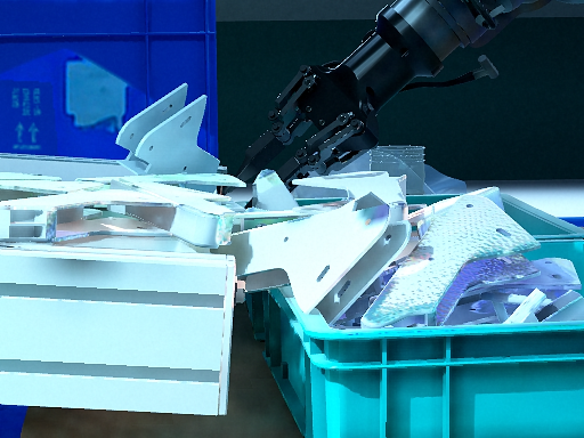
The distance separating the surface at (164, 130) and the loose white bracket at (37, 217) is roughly 24.6 centimeters.
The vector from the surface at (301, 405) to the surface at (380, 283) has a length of 10.9 centimeters.
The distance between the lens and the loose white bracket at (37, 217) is 83.4 centimeters.
